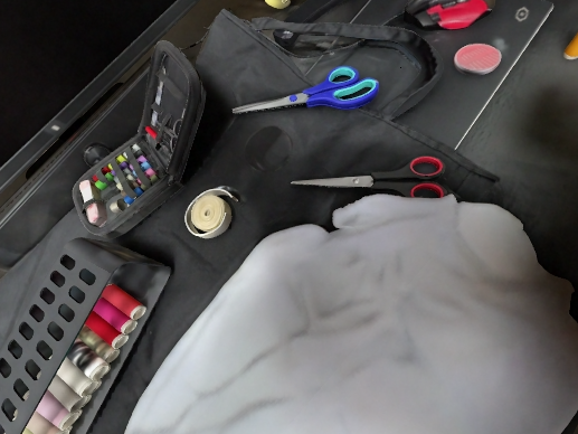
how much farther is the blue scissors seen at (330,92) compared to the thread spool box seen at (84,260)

0.094 m

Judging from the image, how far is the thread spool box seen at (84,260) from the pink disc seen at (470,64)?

0.510 m

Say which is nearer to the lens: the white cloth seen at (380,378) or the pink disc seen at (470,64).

the white cloth

